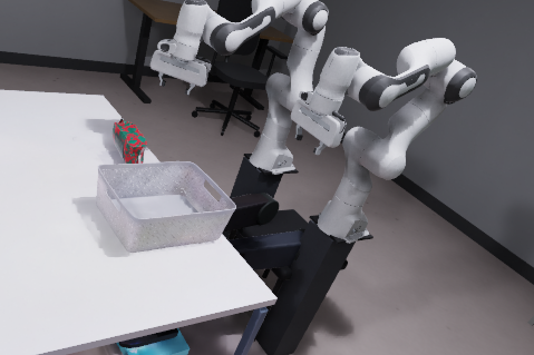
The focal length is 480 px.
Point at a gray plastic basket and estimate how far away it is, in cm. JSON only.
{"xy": [156, 222], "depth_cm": 127.9}
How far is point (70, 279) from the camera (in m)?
1.175
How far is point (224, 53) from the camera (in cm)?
157.1
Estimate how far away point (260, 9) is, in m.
1.584
